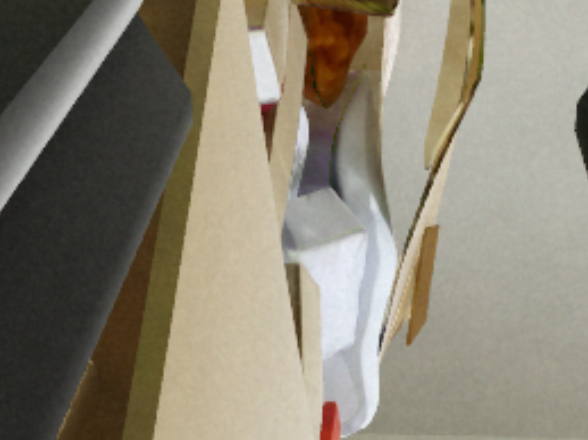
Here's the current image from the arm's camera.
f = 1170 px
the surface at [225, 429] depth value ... 165 millimeters.
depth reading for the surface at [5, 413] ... 67 millimeters.
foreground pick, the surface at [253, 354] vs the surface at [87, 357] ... The surface at [87, 357].
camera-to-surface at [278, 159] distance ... 632 millimeters.
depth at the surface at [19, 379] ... 69 millimeters.
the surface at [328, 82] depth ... 742 millimeters.
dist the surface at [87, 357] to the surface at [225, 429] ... 88 millimeters.
